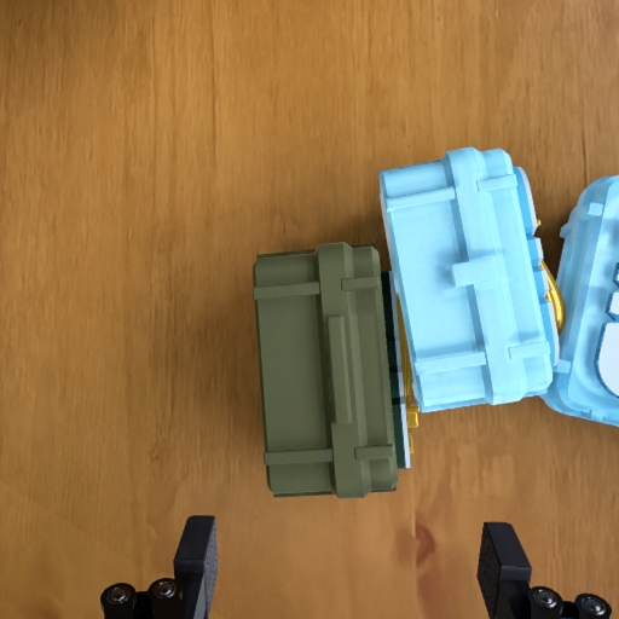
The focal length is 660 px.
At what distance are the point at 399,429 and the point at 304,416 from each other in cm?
3.6

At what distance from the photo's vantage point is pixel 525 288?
0.24 m

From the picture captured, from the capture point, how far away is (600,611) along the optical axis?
14.5cm

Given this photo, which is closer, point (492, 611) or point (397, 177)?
point (492, 611)

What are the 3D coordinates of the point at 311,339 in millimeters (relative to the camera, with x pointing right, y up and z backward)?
(1, -11, -248)

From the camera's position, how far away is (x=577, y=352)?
25.0cm

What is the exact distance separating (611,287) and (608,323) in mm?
14

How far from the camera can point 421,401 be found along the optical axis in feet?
0.80

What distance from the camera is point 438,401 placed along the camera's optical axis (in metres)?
0.24

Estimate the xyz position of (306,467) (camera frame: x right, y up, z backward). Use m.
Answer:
(-0.001, -0.058, -0.245)

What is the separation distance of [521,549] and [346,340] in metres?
0.10

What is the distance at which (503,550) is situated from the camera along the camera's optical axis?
0.16 meters

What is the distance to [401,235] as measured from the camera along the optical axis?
247mm

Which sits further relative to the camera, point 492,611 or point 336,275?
point 336,275

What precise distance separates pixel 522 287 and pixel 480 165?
0.05 m

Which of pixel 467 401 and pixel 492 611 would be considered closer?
pixel 492 611

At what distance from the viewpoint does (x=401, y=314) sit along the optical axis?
0.872 feet
